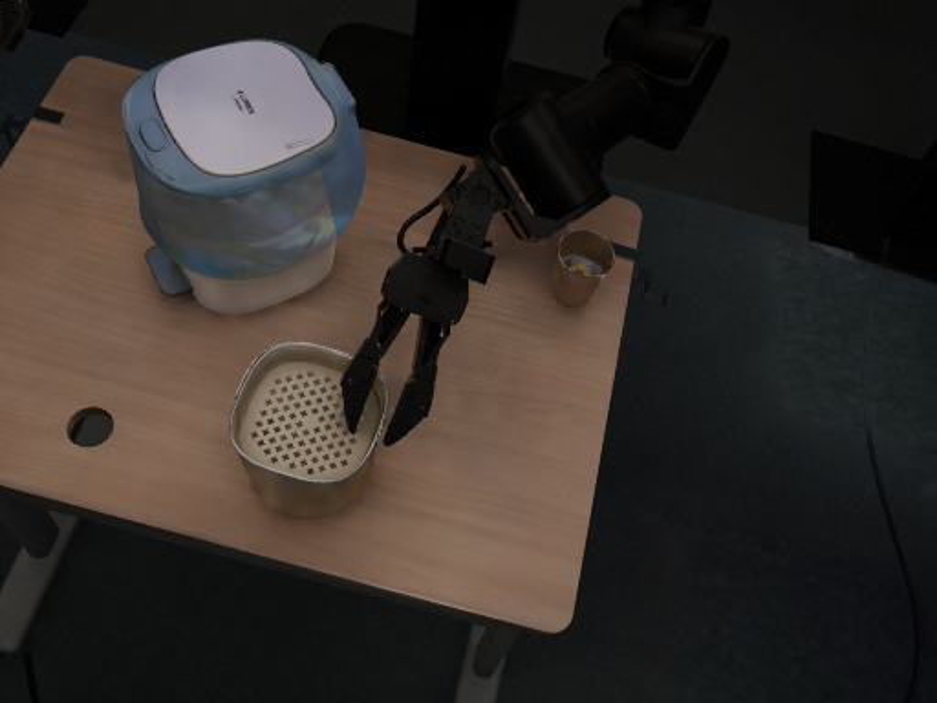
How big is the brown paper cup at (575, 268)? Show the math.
Actual size: about 9.7 cm
Edge pixels: (554, 299), (599, 234)
Size in the image = sqrt((599 - 554)^2 + (299 - 234)^2) = 79 px
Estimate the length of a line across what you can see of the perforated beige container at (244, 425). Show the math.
Actual size: about 14.3 cm
Edge pixels: (241, 390), (378, 435)
Size in the image = sqrt((378 - 241)^2 + (435 - 390)^2) = 144 px
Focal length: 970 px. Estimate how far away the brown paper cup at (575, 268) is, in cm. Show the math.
Depth = focal length * actual size / size in the image = 970 * 9.7 / 79 = 119.1 cm
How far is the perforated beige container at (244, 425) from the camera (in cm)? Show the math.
Depth = focal length * actual size / size in the image = 970 * 14.3 / 144 = 96.3 cm
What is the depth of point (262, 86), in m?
0.988
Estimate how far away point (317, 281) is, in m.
1.167
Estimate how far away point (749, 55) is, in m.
2.485
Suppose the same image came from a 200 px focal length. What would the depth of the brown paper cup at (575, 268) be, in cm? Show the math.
Depth = focal length * actual size / size in the image = 200 * 9.7 / 79 = 24.6 cm
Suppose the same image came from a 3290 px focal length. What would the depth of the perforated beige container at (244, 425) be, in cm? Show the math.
Depth = focal length * actual size / size in the image = 3290 * 14.3 / 144 = 326.7 cm
